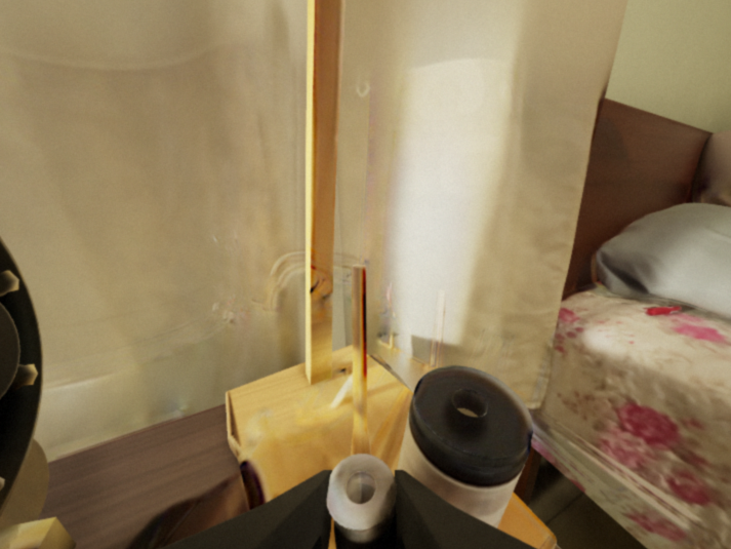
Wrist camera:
how about the grey pillow at x=730, y=241, is it farther than 20 centimetres from the camera
Reply YES or NO.
Answer:
YES
How far from the camera would you say the spot at pixel x=665, y=257 is, in cm? No need to be exact. Write numbers in words.
Answer:
fifty-two centimetres
How far does the spot at pixel x=566, y=453 lie from the point of view of this shot, in cm? No need to be exact. Write numbers in words.
Answer:
fifty-three centimetres
